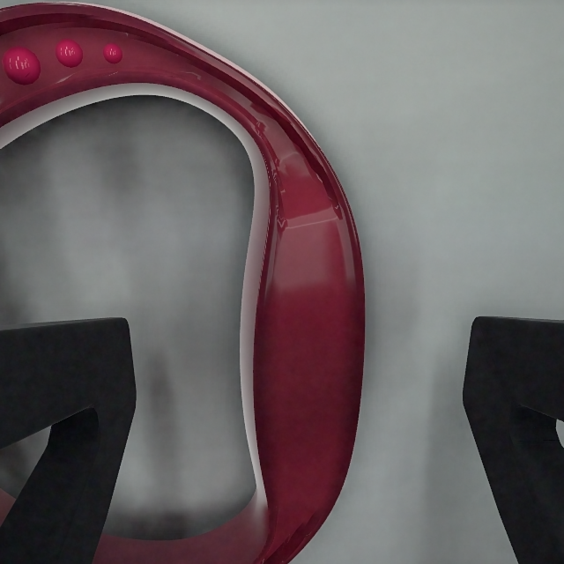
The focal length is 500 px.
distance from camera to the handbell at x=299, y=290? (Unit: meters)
0.072 m
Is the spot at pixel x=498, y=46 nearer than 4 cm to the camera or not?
no
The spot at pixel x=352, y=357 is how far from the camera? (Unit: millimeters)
77 mm
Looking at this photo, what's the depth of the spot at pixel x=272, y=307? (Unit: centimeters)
7.2 cm
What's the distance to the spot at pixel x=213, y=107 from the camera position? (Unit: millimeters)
64 mm
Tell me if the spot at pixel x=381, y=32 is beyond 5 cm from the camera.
yes
